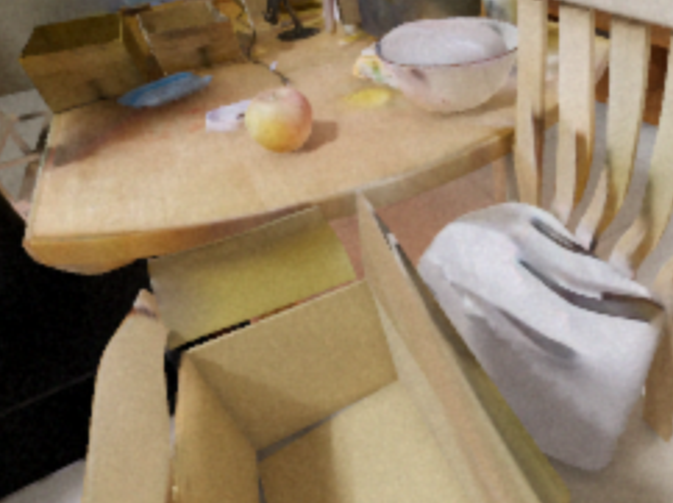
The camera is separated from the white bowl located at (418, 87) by 22 inches.
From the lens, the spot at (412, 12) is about 31 inches away.
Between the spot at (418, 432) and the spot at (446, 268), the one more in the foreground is the spot at (446, 268).
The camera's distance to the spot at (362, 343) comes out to 24 inches.
